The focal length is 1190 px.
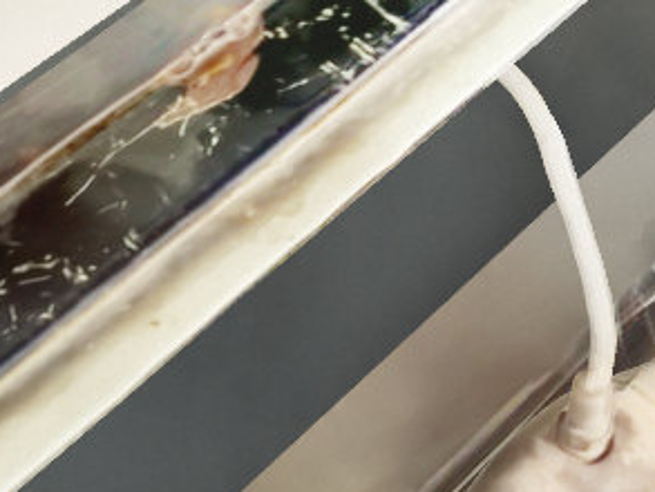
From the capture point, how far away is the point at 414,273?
0.600 metres

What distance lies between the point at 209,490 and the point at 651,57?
0.334 meters

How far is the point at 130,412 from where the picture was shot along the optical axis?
0.500 meters

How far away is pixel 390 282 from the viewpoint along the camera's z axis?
1.929 ft

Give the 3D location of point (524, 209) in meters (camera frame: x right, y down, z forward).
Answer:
(0.107, -0.020, 0.644)

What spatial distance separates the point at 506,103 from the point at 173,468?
23.2 centimetres

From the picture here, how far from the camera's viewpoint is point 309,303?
549 millimetres

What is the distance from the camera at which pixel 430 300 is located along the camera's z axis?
2.053 ft

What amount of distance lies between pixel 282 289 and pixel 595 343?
14.5 cm

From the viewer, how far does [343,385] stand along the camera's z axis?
0.610 metres

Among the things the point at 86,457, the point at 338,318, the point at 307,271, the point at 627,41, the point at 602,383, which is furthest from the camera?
the point at 627,41

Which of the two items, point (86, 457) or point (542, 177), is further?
point (542, 177)

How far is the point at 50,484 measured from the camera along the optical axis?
48.9 centimetres

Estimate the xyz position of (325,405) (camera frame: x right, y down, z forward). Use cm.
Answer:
(-0.1, 8.1, 60.8)

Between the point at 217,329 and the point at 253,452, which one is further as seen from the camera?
the point at 253,452

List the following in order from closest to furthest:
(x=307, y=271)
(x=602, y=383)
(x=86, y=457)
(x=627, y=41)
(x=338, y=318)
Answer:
(x=602, y=383)
(x=86, y=457)
(x=307, y=271)
(x=338, y=318)
(x=627, y=41)

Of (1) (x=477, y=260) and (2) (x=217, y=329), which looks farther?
(1) (x=477, y=260)

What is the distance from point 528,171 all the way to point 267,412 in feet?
0.614

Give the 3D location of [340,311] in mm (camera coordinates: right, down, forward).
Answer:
(7, 31, 571)

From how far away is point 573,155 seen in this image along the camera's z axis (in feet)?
2.136

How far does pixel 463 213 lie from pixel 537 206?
0.070m

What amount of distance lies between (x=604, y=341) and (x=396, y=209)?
0.459ft

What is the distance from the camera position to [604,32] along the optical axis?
604 mm
